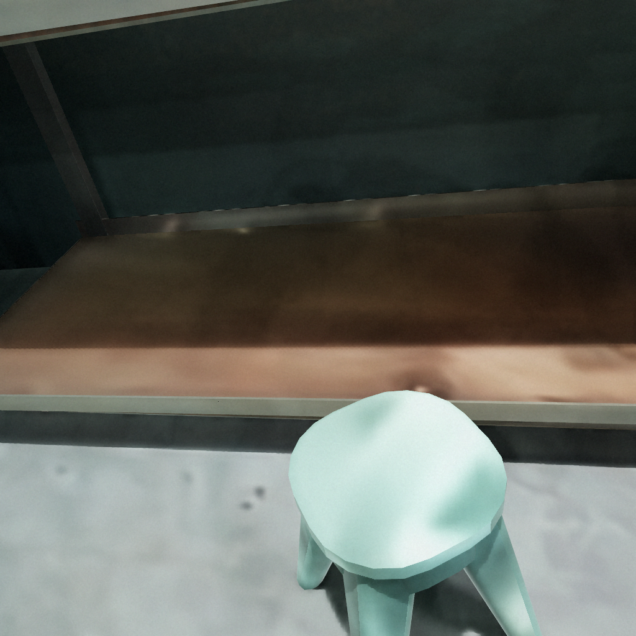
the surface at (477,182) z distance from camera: 47.6 inches
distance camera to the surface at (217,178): 51.1 inches
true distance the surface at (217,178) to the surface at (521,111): 26.1 inches
